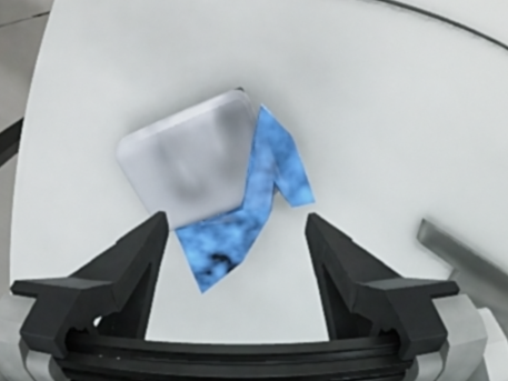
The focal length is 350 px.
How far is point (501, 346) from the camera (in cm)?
7.0
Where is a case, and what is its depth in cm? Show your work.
Position in the image: (228, 180)
Endpoints: (178, 112), (258, 233)
Span in the image = sqrt((258 - 178)**2 + (233 - 112)**2) = 145 px
Actual span ~ 9.4 cm
Depth = focal length * actual span / span in the image = 350 * 9.4 / 145 = 22.7 cm
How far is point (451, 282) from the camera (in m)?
0.084
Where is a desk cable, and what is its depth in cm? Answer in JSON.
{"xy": [470, 29], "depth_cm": 19.5}
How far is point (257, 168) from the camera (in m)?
0.208
